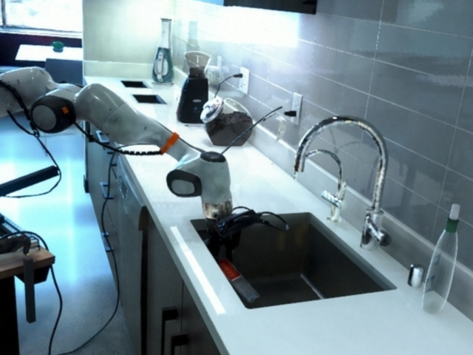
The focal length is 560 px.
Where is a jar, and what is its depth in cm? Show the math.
Pixel: (214, 108)
Opposite edges: (201, 119), (221, 99)
Apparent size = √((221 − 201)² + (119 − 99)²) = 28 px
Actual size ≈ 12.6 cm
Depth = focal length × actual size / apparent size = 560 × 12.6 / 28 = 252.0 cm
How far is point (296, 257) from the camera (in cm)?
190.3
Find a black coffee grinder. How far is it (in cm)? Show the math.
Pixel: (194, 100)
Opposite edges: (189, 123), (199, 56)
Apparent size = √((199 − 189)² + (123 − 56)²) = 68 px
Actual size ≈ 33.8 cm
Depth = focal length × actual size / apparent size = 560 × 33.8 / 68 = 278.4 cm
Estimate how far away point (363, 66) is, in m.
1.703
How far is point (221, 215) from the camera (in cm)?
157.2
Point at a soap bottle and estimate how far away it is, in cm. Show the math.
Pixel: (434, 305)
Opposite edges: (431, 313), (455, 204)
Apparent size = √((455 − 431)² + (313 − 204)²) = 112 px
Actual size ≈ 26.8 cm
Depth = focal length × actual size / apparent size = 560 × 26.8 / 112 = 134.0 cm
